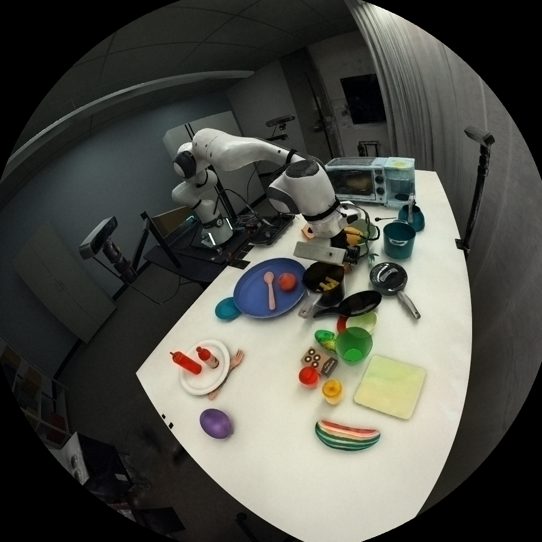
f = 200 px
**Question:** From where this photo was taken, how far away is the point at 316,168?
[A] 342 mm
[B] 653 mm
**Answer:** A

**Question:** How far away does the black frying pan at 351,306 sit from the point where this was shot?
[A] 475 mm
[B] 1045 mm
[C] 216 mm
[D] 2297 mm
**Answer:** A

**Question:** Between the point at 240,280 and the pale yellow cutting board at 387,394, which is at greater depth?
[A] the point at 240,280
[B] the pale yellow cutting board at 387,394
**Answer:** A

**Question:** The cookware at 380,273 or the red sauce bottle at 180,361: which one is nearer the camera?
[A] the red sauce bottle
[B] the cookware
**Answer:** A

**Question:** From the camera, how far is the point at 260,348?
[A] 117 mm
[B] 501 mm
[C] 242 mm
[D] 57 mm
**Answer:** B

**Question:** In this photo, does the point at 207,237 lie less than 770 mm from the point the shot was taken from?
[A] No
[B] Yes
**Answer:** A

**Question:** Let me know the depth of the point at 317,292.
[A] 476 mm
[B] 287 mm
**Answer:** A

